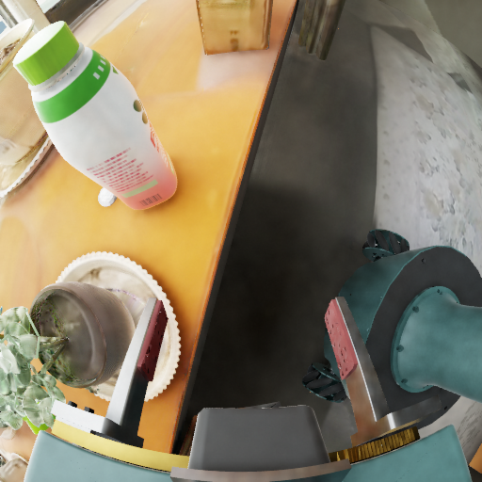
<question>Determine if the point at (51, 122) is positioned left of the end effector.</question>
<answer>Yep</answer>
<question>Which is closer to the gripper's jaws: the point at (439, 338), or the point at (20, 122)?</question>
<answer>point at (20, 122)</answer>
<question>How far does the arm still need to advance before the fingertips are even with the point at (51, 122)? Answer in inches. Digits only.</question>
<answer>0.8</answer>
